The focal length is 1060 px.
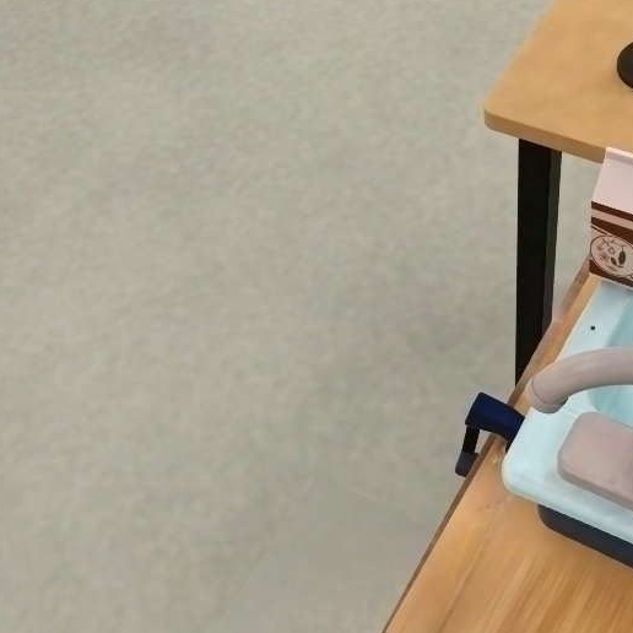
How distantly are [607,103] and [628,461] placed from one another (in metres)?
0.466

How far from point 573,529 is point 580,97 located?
47.5cm

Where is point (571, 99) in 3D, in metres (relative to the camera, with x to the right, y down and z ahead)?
(0.242, -0.205, 1.007)

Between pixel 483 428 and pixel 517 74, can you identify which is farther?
pixel 517 74

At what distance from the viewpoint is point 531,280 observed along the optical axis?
125.0 centimetres

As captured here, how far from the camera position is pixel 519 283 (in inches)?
49.95

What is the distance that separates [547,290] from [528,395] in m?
0.755

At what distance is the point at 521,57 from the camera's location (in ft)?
3.450

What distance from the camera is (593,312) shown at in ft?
2.381

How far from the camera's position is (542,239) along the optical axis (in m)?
1.182

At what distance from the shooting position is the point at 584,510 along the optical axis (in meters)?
0.641

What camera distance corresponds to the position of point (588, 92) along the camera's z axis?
1009mm

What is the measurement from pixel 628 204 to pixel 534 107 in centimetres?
36.0

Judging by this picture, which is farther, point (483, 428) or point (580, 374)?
point (483, 428)

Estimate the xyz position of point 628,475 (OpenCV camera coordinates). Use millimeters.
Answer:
(191, 97, 636)

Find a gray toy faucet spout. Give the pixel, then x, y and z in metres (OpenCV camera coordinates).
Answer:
[563,371], at (0.123, 0.027, 0.522)

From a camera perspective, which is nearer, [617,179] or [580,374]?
[580,374]

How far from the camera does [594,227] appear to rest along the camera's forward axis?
702mm
